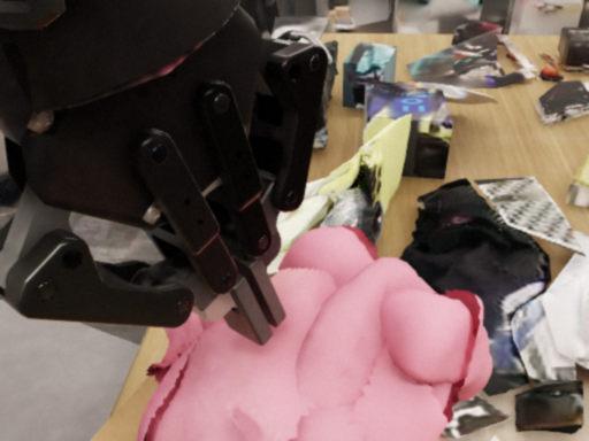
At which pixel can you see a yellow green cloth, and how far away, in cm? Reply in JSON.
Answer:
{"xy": [374, 169], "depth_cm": 95.8}

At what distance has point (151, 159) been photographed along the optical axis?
0.158 meters

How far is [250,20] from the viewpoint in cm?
18.1

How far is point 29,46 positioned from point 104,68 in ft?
0.050

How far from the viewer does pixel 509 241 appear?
945mm

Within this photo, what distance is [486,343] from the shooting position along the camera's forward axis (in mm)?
251

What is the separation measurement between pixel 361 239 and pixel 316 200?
81.4 cm

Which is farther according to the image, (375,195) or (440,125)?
(440,125)

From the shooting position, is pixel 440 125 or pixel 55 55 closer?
pixel 55 55

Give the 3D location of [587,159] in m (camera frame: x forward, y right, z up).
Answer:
(1.197, 0.591, 0.124)

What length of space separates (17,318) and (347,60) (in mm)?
947

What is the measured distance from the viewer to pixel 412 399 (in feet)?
0.774

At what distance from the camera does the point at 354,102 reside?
151.0 centimetres

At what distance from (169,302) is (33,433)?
0.887 m

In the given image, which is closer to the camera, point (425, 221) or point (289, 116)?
point (289, 116)

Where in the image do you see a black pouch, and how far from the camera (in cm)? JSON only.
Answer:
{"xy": [545, 407], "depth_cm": 74.2}

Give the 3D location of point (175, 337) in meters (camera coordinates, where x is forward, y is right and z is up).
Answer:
(0.387, -0.078, -0.076)

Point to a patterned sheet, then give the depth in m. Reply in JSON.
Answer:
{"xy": [535, 213], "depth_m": 1.008}

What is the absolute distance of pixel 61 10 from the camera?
102 millimetres

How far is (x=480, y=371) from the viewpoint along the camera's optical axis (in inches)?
10.03
